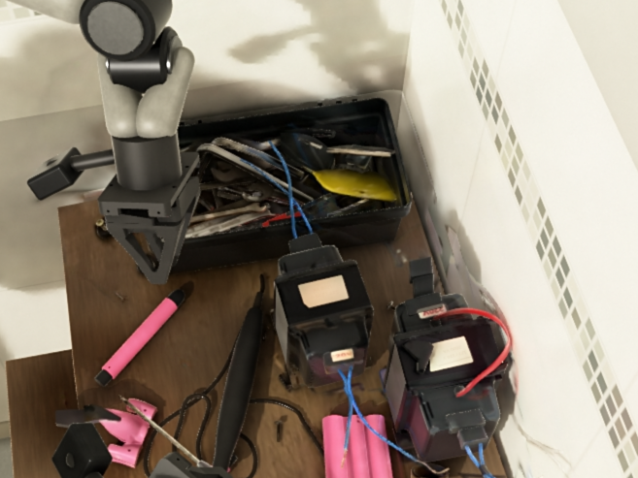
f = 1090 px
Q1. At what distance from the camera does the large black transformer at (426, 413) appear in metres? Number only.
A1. 1.15

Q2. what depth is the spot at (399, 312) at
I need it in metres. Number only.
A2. 1.20

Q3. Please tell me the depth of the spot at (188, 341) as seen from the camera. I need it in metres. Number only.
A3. 1.32

